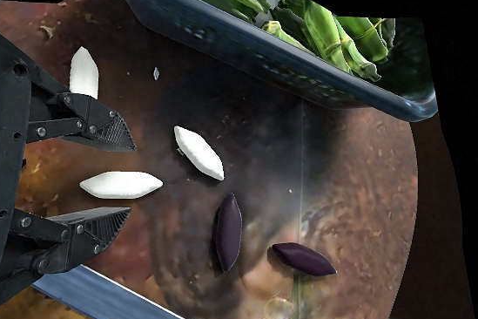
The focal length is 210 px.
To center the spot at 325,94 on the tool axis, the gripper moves 204 millimeters right and 93 millimeters up.
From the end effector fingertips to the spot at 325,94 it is 229 millimeters.
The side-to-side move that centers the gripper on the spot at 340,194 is 231 millimeters right.
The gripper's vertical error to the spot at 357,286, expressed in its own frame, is 119 millimeters down.
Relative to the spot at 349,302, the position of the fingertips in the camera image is higher.
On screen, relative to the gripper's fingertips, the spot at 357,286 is lower.
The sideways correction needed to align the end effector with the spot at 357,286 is 239 millimeters right.
